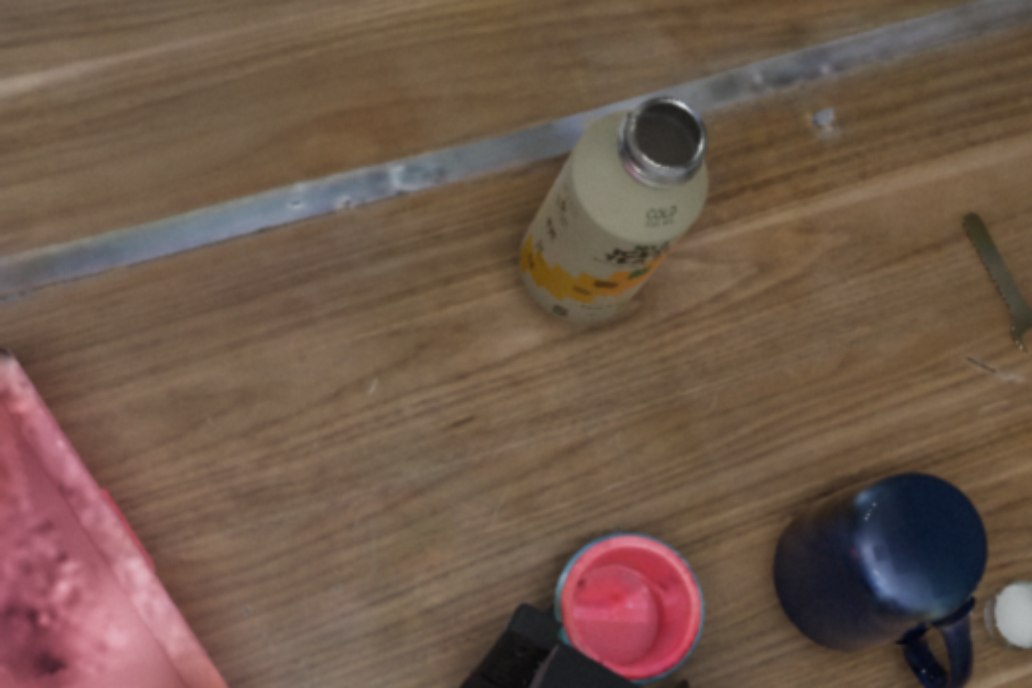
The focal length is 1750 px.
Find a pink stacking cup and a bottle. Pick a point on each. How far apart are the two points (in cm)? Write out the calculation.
Pink stacking cup: pixel (644, 611), depth ≈ 90.2 cm
Bottle: pixel (582, 266), depth ≈ 85.1 cm
Offset across the image ≈ 17.4 cm
Depth offset = 90.2 − 85.1 = 5.1 cm
Straight-line distance = √(offset across the image² + depth offset²) = √(17.4² + 5.1²) = 18.1 cm
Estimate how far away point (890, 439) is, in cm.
96.4
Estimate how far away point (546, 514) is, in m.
0.906
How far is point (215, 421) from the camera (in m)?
0.873
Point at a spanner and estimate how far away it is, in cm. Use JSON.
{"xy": [971, 225], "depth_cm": 100.0}
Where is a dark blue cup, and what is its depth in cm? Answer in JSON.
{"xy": [900, 575], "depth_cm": 83.4}
